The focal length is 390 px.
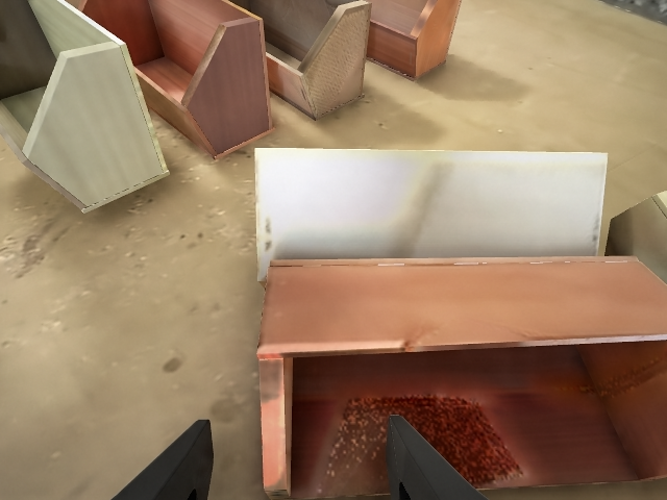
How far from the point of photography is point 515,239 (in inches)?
5.43

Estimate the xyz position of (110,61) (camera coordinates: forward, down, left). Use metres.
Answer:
(0.143, -0.068, 0.081)

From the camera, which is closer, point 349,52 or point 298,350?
point 298,350

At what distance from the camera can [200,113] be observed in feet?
0.627

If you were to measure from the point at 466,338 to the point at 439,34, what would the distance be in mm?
243

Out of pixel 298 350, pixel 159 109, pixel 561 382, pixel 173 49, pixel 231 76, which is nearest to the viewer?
pixel 298 350

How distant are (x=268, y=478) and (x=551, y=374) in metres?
0.107

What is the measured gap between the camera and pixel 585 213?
13.8 cm

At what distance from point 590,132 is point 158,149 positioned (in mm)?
256

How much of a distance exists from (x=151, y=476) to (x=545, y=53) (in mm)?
382

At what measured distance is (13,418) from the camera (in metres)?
0.129

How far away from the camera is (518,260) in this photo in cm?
12.8

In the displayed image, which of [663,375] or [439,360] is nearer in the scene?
[663,375]

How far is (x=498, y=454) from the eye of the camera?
5.00 inches

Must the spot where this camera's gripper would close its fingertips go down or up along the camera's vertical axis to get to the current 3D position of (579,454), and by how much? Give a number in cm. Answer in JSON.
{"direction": "down", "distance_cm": 1.9}

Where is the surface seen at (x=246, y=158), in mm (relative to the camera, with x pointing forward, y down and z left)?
(219, -51, 48)

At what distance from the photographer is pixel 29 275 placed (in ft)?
0.538

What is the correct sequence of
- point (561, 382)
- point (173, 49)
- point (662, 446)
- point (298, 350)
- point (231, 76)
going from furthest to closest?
point (173, 49)
point (231, 76)
point (561, 382)
point (662, 446)
point (298, 350)

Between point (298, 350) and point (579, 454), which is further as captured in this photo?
point (579, 454)

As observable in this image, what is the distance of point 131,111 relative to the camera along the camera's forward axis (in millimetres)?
159

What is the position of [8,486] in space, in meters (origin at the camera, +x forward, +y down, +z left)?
(0.118, 0.071, 0.097)

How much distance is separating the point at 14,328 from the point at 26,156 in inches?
2.54

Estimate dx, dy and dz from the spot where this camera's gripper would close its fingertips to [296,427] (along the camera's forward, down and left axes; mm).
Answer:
(28, 10, 4)

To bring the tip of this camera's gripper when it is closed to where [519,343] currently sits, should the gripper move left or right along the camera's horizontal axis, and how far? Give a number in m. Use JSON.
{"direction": "right", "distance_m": 0.056}

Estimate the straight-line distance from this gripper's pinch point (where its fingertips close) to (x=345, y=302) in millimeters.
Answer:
36

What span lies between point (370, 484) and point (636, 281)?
0.337 ft

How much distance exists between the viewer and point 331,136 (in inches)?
9.27
